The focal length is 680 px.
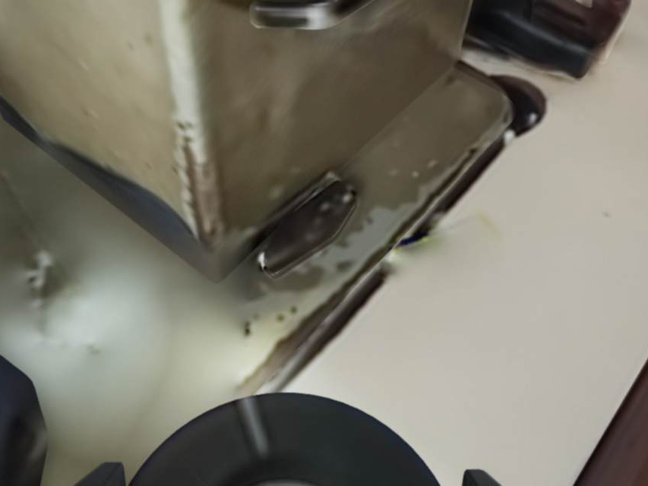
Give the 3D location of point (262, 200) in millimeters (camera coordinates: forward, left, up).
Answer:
(210, 19, 13)

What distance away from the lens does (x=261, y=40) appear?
0.163 meters

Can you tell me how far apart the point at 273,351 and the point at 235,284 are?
27mm

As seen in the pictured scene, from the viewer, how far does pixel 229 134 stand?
6.86 inches

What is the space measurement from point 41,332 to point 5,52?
0.086 meters

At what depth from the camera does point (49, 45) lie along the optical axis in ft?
0.597

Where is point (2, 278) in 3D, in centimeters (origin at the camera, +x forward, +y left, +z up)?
(21.2, 10.1, -1.1)

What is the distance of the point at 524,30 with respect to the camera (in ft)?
0.988

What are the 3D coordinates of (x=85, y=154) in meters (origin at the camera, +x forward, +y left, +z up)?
(0.217, 0.077, 0.028)

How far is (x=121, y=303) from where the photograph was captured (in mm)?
210

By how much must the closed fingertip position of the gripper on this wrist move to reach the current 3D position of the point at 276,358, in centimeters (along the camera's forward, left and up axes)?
(9.5, 0.9, 0.6)

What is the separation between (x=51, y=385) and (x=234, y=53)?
4.25 inches

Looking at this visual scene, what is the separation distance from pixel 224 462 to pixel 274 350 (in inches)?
3.78

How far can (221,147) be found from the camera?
0.572 ft

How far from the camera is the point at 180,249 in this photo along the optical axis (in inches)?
8.50

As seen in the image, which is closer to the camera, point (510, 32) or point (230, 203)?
point (230, 203)

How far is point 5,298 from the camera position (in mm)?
208

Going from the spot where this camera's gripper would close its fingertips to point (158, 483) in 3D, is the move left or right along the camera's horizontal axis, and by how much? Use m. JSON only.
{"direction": "left", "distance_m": 0.021}

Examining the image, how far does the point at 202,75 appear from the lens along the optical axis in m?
0.152

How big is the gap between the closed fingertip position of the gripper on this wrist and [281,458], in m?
0.006

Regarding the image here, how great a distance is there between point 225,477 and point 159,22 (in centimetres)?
9.1

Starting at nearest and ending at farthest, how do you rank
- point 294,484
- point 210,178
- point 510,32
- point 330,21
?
point 294,484, point 330,21, point 210,178, point 510,32

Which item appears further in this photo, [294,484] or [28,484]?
[28,484]

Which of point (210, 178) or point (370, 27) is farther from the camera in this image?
point (370, 27)

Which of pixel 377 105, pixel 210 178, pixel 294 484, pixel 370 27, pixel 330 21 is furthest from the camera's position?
pixel 377 105
